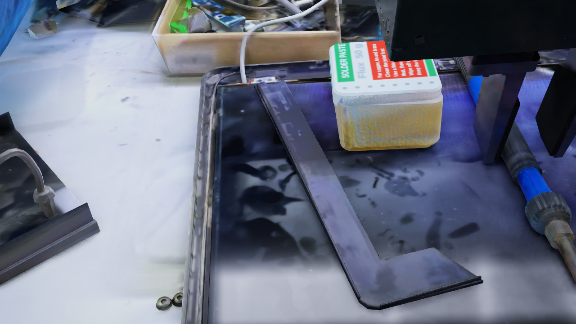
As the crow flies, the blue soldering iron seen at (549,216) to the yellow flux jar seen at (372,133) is 93 millimeters.
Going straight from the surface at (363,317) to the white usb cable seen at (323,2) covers 225 millimeters.
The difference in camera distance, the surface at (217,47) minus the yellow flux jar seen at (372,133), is 74 millimeters.
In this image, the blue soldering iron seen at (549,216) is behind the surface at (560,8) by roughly 54 millimeters.
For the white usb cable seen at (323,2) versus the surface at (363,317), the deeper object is the white usb cable seen at (323,2).
